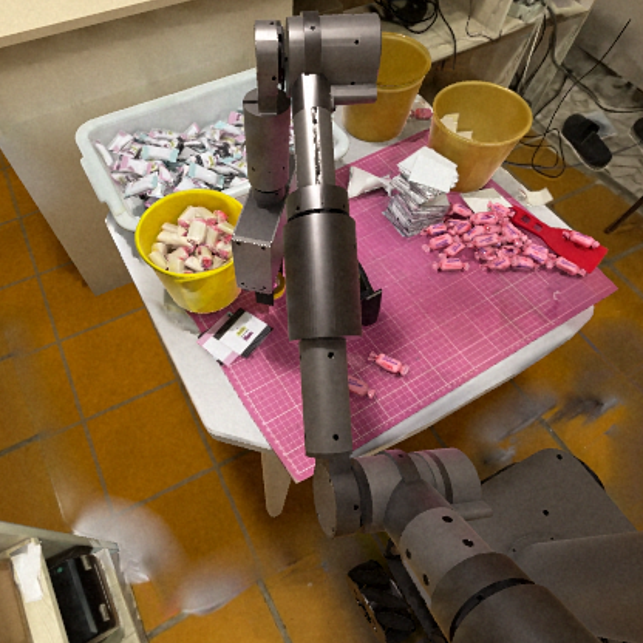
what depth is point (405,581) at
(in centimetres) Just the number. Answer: 95.7
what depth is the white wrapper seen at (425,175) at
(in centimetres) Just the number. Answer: 73.2
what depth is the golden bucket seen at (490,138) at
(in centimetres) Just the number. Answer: 86.2
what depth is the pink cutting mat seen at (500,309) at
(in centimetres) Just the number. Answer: 70.2
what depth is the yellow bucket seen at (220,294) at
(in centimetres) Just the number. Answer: 60.9
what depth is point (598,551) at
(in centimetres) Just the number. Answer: 67.6
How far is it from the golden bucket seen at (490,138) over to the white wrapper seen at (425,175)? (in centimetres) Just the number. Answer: 21.6
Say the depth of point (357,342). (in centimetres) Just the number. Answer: 64.4
